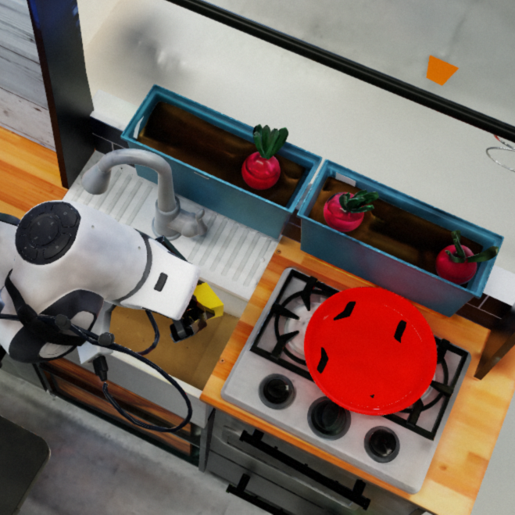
How wide is the red plate @ 363,363? Reply in plain English.
The width across the red plate @ 363,363 works out to 0.6 feet.
Report the depth value at the red plate @ 363,363. Reply in plain English.
In this image, the depth of the red plate @ 363,363 is roughly 4.1 feet.
